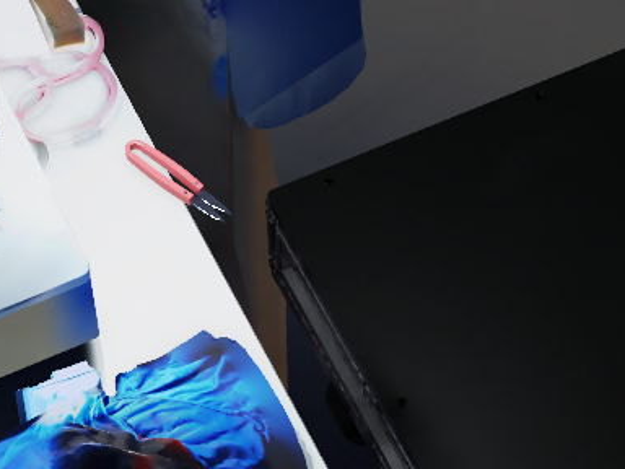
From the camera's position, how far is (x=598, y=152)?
2597mm

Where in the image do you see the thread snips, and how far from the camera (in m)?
[178, 191], 2.115 m

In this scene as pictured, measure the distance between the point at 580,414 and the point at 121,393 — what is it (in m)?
0.589

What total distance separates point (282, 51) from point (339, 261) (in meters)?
0.232

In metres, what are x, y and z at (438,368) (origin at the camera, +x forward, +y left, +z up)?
(2.470, -0.112, -0.120)

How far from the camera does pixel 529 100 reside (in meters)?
2.632

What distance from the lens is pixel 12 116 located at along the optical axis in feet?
6.726

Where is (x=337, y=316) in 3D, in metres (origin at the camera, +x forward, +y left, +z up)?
(2.502, -0.023, -0.074)

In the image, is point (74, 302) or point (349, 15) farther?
point (349, 15)

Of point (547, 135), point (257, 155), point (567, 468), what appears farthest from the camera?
point (257, 155)

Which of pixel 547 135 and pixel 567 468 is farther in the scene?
pixel 547 135

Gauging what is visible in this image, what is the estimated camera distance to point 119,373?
1.995m

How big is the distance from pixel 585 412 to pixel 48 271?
0.648m

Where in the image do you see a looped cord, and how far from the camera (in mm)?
[98,121], 2157 mm

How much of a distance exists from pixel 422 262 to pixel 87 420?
62.8cm

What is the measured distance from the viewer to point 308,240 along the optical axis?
2549mm

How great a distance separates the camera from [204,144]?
2.611m

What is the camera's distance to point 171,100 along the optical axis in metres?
2.638

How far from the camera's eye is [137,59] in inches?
104.87
